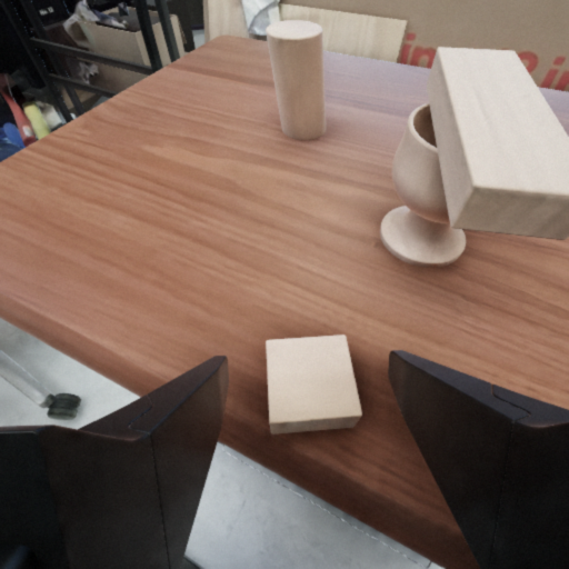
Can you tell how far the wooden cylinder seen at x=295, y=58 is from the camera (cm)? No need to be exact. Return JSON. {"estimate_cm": 18}
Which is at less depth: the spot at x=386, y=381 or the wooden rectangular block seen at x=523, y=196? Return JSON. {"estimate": "wooden rectangular block seen at x=523, y=196"}
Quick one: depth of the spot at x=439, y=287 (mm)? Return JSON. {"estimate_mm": 147}
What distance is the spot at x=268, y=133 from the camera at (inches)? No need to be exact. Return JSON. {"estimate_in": 9}
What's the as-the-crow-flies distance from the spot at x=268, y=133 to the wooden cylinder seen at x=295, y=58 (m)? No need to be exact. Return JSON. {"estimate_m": 0.06}
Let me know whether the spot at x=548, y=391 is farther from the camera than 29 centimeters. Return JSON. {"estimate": false}
